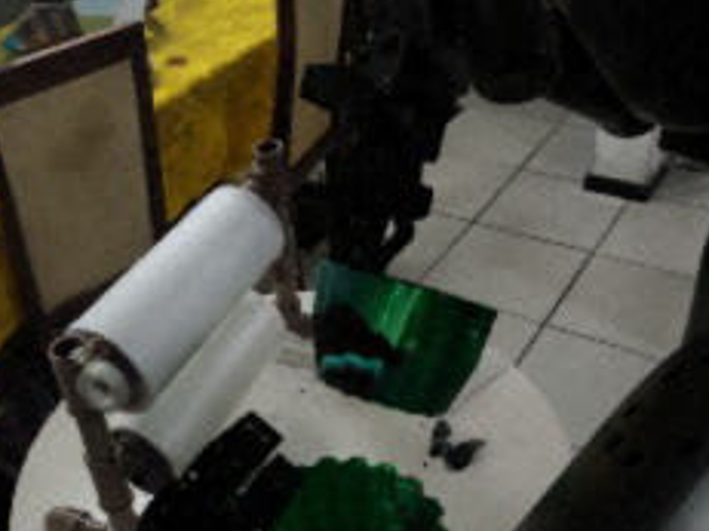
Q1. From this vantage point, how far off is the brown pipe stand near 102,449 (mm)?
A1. 711

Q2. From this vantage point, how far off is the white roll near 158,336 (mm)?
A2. 719

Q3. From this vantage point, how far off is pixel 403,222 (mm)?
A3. 766

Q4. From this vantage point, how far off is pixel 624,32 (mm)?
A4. 388

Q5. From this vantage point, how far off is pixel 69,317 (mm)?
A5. 1947

